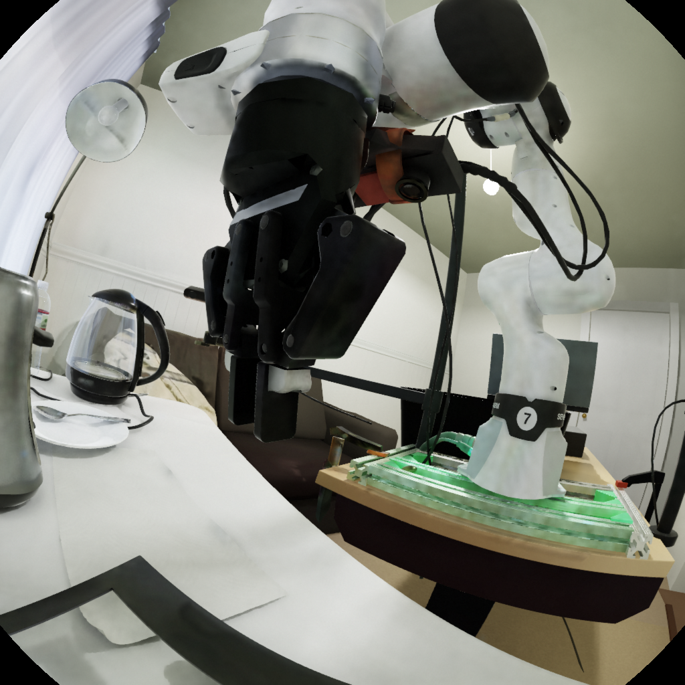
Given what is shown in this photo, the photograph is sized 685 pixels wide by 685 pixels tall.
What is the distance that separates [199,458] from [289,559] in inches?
9.26

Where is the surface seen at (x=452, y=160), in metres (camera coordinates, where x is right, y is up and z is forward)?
(0.070, 0.116, 0.162)

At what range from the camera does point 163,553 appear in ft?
0.55

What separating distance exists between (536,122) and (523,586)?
0.72 m

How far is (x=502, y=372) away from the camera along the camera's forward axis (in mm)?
429

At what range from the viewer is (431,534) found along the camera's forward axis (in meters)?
0.38

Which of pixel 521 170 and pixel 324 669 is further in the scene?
pixel 521 170

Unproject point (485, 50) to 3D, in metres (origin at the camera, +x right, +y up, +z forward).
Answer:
(0.086, 0.176, 0.109)

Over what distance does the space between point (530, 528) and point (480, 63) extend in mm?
488

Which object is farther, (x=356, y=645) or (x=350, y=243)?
(x=356, y=645)

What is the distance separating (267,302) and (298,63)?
0.12 metres

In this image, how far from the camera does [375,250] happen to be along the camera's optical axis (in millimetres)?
102

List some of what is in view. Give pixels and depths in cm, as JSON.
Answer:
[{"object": "floor lamp", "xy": [111, 137], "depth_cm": 44.4}, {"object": "silver spoon", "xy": [53, 415], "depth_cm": 29.2}, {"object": "glass kettle", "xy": [117, 359], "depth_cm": 45.1}]

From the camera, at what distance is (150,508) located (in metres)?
0.22

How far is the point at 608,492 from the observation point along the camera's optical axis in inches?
13.91

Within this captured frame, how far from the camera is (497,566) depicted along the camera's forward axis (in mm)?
307

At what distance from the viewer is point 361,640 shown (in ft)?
0.43

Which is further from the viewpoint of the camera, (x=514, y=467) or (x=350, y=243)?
(x=514, y=467)
